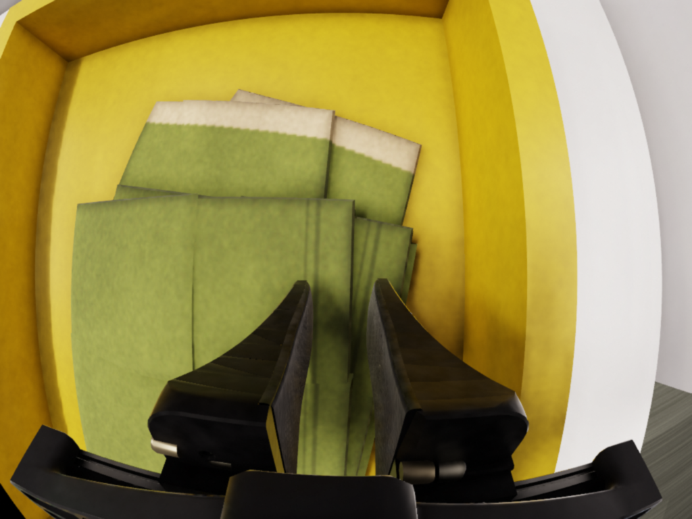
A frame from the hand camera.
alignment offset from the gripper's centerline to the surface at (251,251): Left 0.04 m and up 0.01 m
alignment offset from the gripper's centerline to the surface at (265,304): Left 0.03 m and down 0.01 m
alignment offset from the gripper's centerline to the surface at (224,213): Left 0.05 m and up 0.02 m
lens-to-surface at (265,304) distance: 0.13 m
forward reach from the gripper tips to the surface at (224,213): 0.03 m
